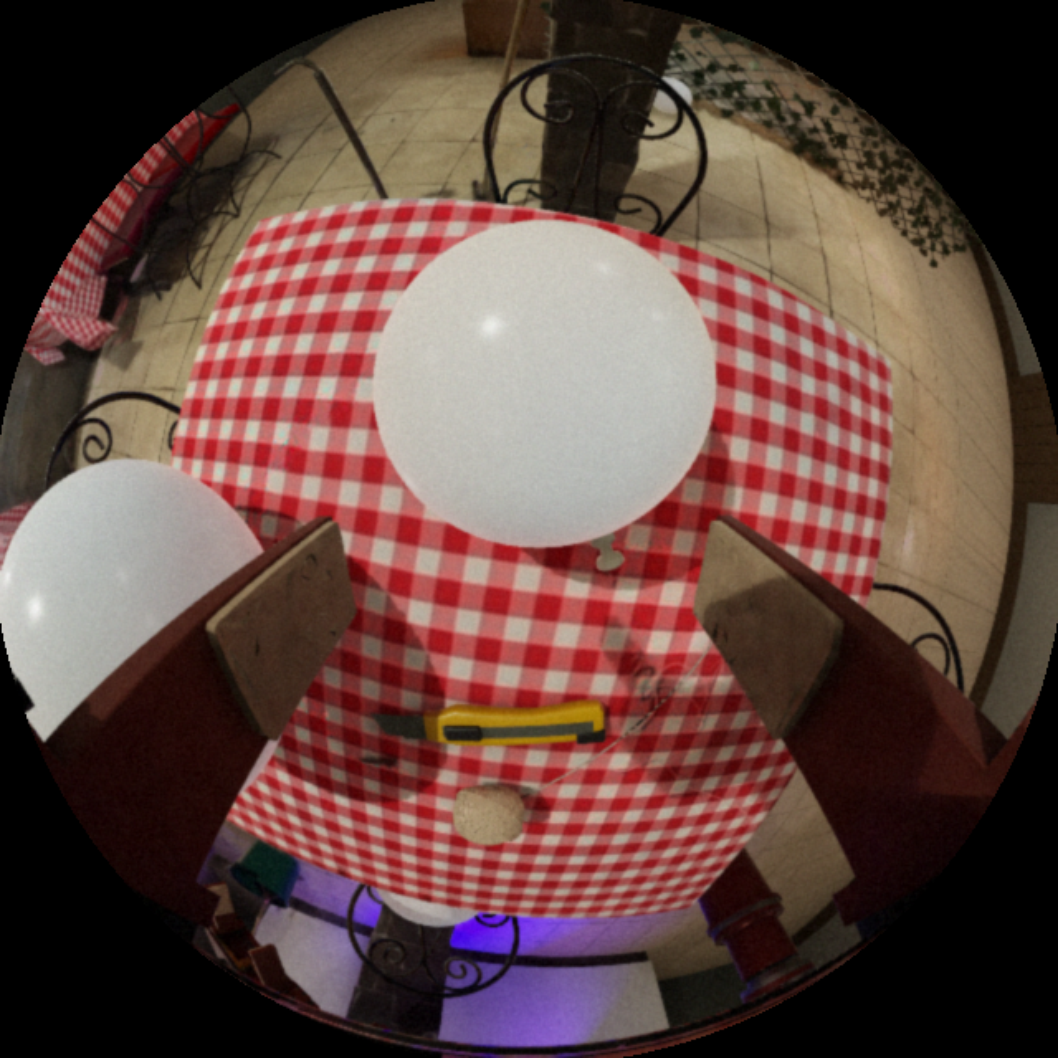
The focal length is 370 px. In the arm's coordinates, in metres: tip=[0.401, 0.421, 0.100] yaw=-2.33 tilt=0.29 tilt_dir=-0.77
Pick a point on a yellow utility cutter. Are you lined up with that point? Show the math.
Yellow utility cutter: at (458, 718)
Going straight down, the gripper lands at: (524, 540)
Gap right in the image ≈ -0.046 m
Gap up in the image ≈ -0.133 m
Image right, in the arm's axes = (cos(yaw), sin(yaw)) = (cos(-2.33), sin(-2.33)) = (-0.688, -0.725)
Image up, in the arm's axes = (-sin(yaw), cos(yaw)) = (0.725, -0.688)
Move = gap right × image right + gap up × image up = -0.046 × (-0.688, -0.725) + (-0.133) × (0.725, -0.688) = (-0.065, 0.125) m
Goal = tip + move = (0.401, 0.421) + (-0.065, 0.125) = (0.336, 0.546) m
Distance to move = √((-0.065)² + 0.125²) = 0.141 m
Lined up (within 0.02 m)? 0.141 ≥ 0.02, so no
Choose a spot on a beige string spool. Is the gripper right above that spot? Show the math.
Beige string spool: at (478, 820)
Going straight down, the gripper lands at: (524, 540)
Gap right in the image ≈ -0.034 m
Gap up in the image ≈ -0.203 m
Image right, in the arm's axes = (cos(yaw), sin(yaw)) = (cos(-2.33), sin(-2.33)) = (-0.688, -0.725)
Image up, in the arm's axes = (-sin(yaw), cos(yaw)) = (0.725, -0.688)
Move = gap right × image right + gap up × image up = -0.034 × (-0.688, -0.725) + (-0.203) × (0.725, -0.688) = (-0.124, 0.164) m
Goal = tip + move = (0.401, 0.421) + (-0.124, 0.164) = (0.277, 0.585) m
Distance to move = √((-0.124)² + 0.164²) = 0.206 m
Lined up (within 0.02 m)? 0.206 ≥ 0.02, so no
